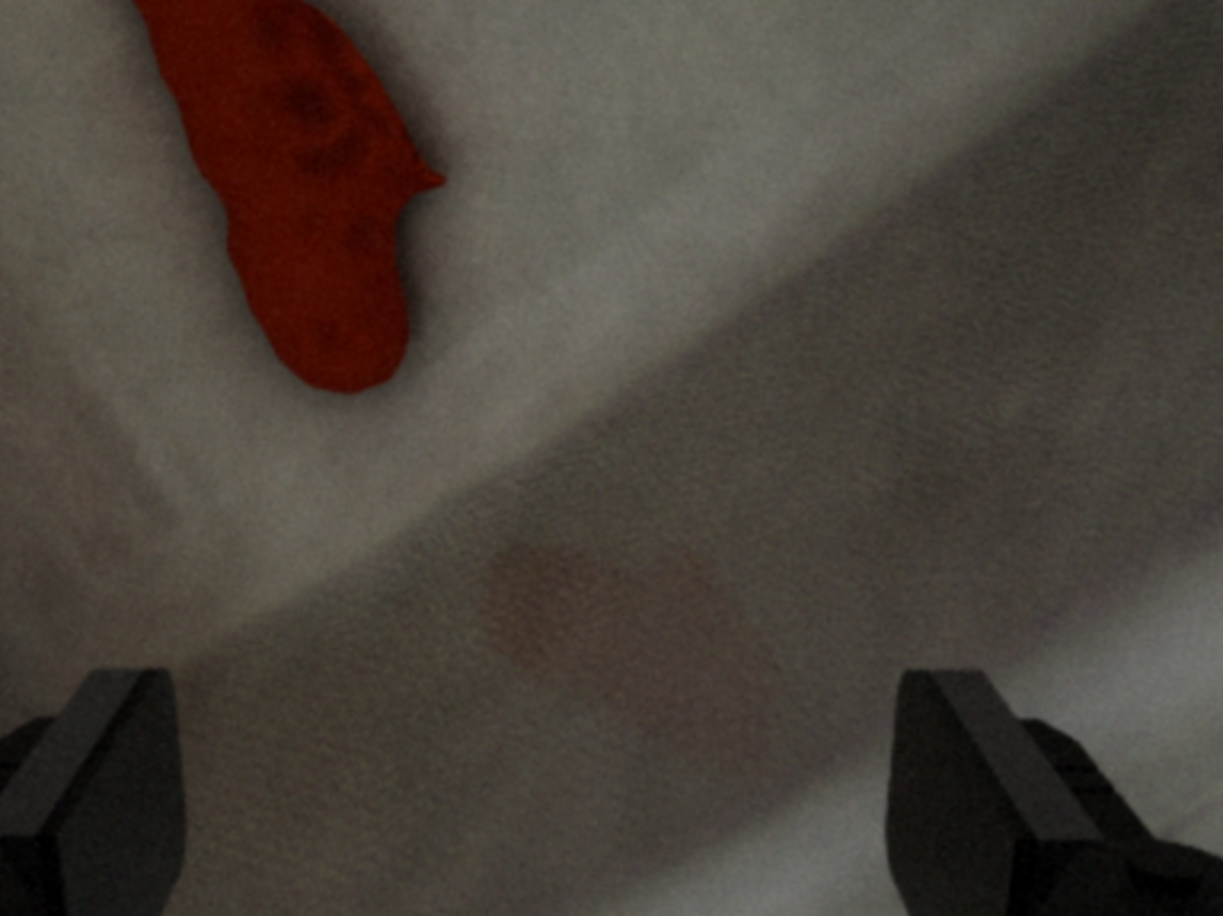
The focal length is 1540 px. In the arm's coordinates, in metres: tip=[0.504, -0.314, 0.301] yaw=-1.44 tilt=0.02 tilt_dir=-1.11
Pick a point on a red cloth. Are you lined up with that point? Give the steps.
Red cloth: at (292, 221)
Where the gripper would land: (518, 332)
Gap right in the image ≈ -0.054 m
Gap up in the image ≈ 0.029 m
Image right, in the arm's axes = (cos(yaw), sin(yaw)) = (cos(-1.44), sin(-1.44)) = (0.130, -0.991)
Image up, in the arm's axes = (-sin(yaw), cos(yaw)) = (0.991, 0.130)
Move = gap right × image right + gap up × image up = -0.054 × (0.130, -0.991) + 0.029 × (0.991, 0.130) = (0.022, 0.057) m
Target = tip + move = (0.504, -0.314) + (0.022, 0.057) = (0.526, -0.257) m
Length of the move = √(0.022² + 0.057²) = 0.061 m
Lined up (within 0.02 m)? 0.061 ≥ 0.02, so no
